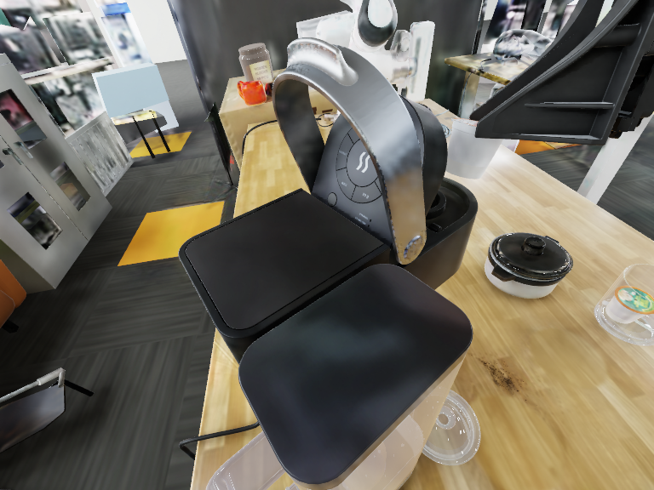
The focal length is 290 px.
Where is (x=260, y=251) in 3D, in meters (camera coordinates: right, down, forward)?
(-0.051, 0.005, 0.221)

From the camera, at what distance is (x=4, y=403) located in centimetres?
123.1

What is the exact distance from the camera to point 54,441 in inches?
43.43

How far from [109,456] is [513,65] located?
2.449 meters

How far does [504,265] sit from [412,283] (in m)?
0.414

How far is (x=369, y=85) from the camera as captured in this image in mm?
156

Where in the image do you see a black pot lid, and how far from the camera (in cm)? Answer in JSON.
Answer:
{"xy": [534, 247], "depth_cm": 49.8}

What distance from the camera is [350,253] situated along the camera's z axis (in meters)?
0.209

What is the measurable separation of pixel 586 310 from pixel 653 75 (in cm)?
45.7

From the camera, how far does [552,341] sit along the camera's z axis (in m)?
0.463

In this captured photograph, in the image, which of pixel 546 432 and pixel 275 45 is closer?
pixel 546 432

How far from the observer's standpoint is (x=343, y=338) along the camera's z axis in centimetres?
15.9

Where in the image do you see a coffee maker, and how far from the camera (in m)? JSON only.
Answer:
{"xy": [232, 261], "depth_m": 0.215}

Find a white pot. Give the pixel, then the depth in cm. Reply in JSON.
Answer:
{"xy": [541, 288], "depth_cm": 49.9}

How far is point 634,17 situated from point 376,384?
0.864 ft

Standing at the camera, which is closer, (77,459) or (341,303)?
(341,303)

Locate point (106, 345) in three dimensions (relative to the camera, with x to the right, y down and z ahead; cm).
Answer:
(-106.5, 48.8, 140.0)

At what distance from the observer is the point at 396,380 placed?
13.9 cm

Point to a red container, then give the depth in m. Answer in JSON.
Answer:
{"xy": [255, 88], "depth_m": 1.351}

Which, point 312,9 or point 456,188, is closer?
point 456,188

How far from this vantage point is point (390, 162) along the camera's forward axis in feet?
0.545

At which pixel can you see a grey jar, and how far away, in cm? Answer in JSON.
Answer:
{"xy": [253, 61], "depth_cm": 154.9}
